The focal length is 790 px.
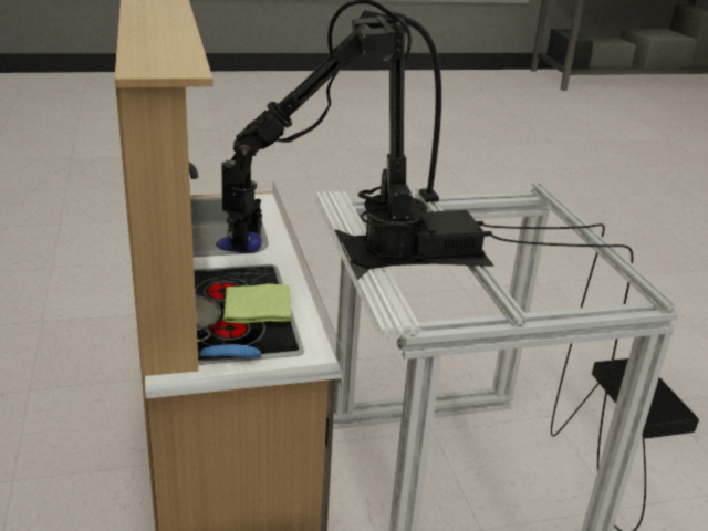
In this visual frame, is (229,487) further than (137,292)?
Yes

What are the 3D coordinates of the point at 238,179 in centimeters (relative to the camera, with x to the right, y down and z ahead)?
(-18.0, -13.4, 122.5)

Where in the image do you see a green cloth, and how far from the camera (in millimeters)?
(267,305), 1243 millimeters

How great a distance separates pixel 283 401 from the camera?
3.797 ft

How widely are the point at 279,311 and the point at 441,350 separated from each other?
0.260m

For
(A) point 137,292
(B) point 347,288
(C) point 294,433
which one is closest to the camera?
(A) point 137,292

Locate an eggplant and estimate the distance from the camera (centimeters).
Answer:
(257, 241), 128.3 centimeters

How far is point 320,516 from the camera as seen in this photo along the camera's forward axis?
1.291 metres

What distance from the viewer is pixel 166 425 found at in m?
1.128

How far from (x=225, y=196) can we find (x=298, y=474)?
45.5cm

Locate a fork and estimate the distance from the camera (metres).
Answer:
(232, 347), 1.127 metres

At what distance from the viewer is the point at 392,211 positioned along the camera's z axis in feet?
4.142

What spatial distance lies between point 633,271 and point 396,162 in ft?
1.481

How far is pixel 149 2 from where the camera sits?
127.2cm

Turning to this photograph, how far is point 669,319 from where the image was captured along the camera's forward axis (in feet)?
4.162

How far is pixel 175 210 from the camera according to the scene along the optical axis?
0.990 m

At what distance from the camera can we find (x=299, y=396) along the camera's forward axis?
116.0cm

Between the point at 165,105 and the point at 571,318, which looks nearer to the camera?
the point at 165,105

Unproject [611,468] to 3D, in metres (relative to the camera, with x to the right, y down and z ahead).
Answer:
(0.465, 0.367, 1.421)

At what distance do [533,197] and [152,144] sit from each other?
3.089 ft
